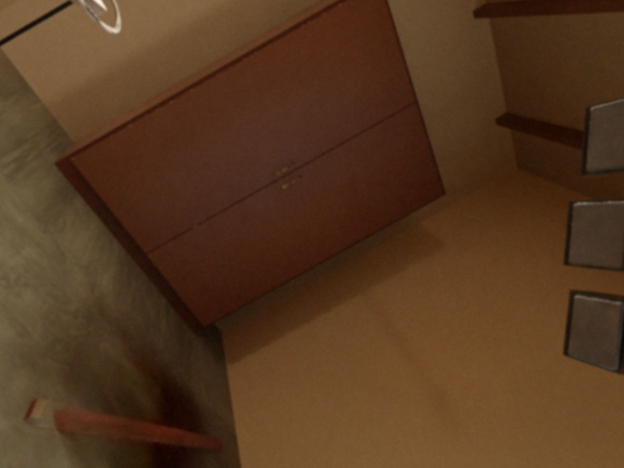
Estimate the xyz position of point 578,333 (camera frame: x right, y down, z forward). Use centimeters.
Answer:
(11.0, 4.3, 18.4)

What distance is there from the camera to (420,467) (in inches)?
69.98

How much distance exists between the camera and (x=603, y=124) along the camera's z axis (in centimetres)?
18.3

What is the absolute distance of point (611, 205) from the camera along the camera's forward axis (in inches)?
7.02

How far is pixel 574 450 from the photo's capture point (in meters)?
1.62

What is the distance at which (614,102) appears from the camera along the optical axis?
0.18 m

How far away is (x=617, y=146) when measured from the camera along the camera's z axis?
0.18 metres

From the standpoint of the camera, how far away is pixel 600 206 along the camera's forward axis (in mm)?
183

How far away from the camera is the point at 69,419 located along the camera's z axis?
1118mm

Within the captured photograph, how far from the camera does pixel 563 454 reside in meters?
1.62
